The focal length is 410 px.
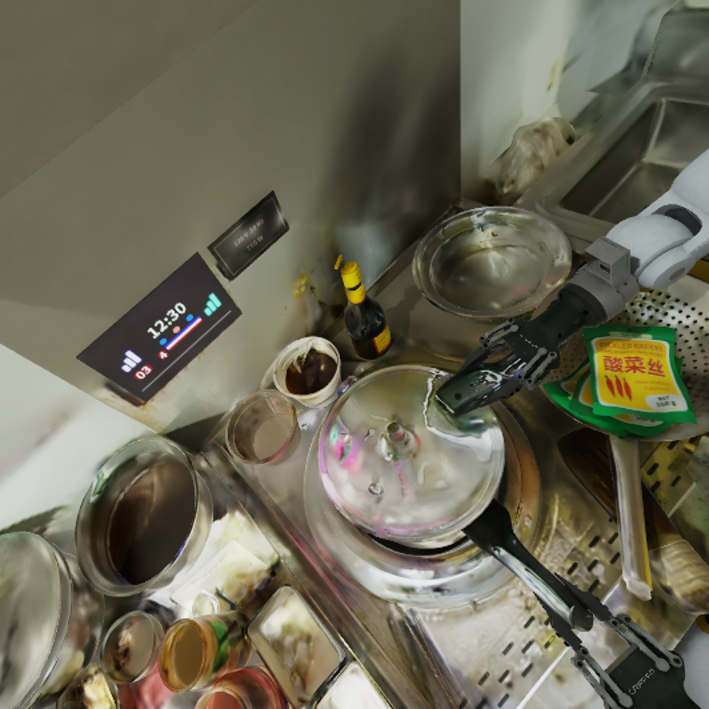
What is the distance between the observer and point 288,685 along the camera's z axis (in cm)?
60.0

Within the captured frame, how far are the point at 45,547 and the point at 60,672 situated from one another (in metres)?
0.198

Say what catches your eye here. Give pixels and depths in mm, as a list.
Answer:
- steel basin (508, 283): 984 mm
- jar (200, 641): 650 mm

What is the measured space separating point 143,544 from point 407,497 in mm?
534

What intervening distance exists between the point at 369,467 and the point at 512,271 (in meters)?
0.622

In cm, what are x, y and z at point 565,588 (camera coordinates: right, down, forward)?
(24.4, 28.0, 52.6)

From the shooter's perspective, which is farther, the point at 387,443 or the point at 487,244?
the point at 487,244

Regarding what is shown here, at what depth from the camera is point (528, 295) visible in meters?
0.956

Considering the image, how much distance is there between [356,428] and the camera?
64.7 cm

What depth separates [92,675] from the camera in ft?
2.140

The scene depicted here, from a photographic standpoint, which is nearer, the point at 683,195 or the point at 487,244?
the point at 683,195

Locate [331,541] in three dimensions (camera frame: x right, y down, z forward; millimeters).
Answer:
(-48, 334, 726)

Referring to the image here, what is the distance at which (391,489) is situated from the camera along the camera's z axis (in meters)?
0.583

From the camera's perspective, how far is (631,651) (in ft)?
1.573

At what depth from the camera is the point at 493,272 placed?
3.303ft

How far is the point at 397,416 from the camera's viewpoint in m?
0.634

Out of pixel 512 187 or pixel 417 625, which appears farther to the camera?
pixel 512 187

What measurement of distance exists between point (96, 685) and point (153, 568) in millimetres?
198
